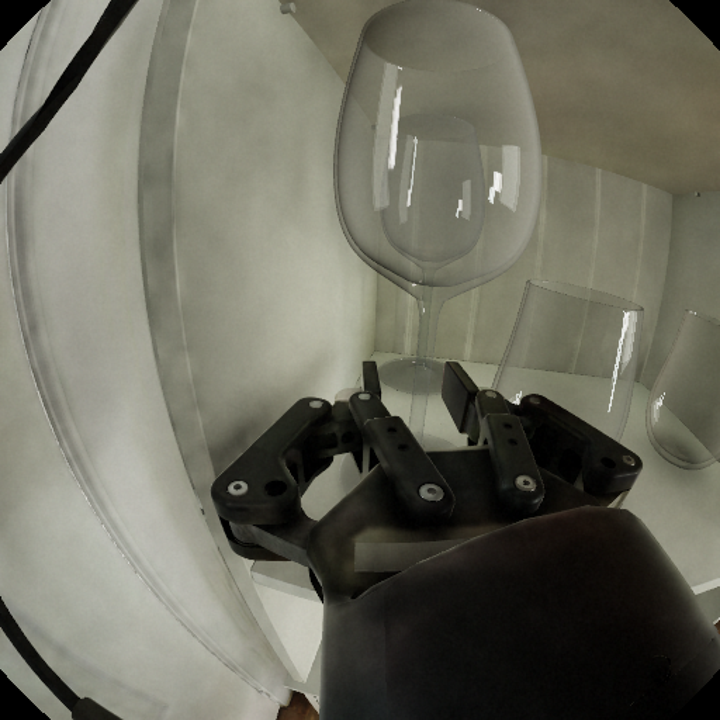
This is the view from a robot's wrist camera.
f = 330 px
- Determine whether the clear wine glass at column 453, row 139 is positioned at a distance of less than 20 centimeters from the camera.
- Yes
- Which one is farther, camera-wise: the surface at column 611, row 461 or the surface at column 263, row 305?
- The surface at column 263, row 305
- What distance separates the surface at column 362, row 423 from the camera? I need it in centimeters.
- About 11 centimeters
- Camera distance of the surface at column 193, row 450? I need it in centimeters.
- About 9 centimeters
